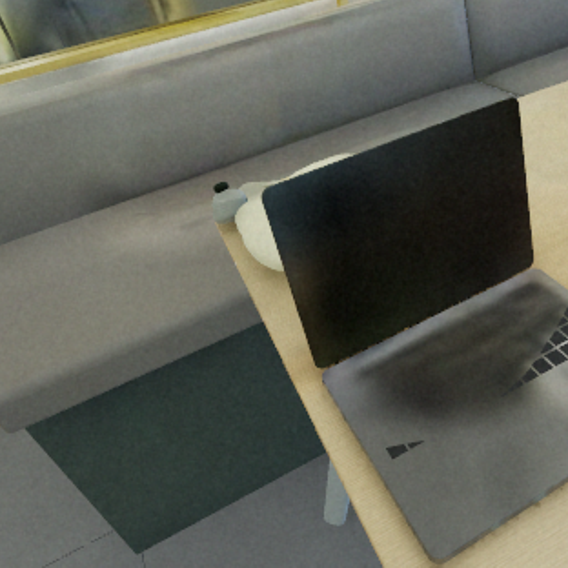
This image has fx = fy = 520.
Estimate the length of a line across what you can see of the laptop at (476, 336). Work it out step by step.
Physical size ~ 33.3 cm
Edge pixels: (362, 151), (567, 482)
Size in the image = sqrt((567 - 362)**2 + (482 - 151)**2) = 389 px
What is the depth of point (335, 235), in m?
0.504
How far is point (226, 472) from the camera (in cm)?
144.4
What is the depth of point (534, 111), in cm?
96.1
